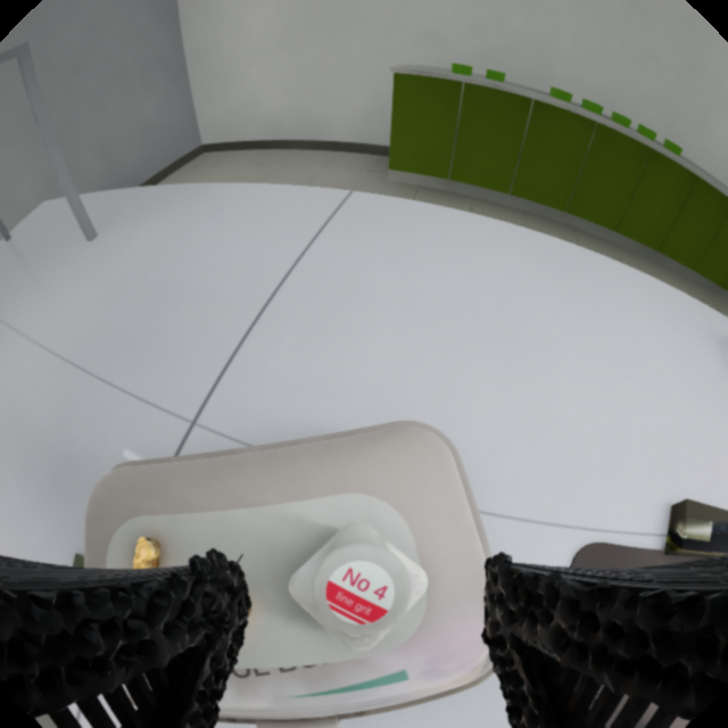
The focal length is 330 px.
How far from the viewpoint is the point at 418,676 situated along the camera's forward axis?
11.1cm

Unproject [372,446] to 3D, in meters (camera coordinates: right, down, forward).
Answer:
(0.005, 0.048, 0.190)

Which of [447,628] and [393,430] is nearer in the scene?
[447,628]

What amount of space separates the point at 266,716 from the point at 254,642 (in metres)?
0.055

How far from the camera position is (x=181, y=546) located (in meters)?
0.142

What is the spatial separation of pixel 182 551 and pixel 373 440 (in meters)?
0.128

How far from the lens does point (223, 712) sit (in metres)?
0.098

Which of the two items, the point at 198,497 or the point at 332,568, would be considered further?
the point at 198,497

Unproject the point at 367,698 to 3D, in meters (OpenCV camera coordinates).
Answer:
(0.002, 0.168, 0.107)

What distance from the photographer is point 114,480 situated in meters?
0.168

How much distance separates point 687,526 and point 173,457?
51.0cm

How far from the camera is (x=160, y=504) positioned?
6.11 inches

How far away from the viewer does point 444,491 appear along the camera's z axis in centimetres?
17.3

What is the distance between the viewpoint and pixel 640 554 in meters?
0.227

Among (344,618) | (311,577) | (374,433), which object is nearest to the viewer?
(344,618)

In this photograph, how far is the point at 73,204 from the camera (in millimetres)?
469

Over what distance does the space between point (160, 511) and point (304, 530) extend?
85 millimetres
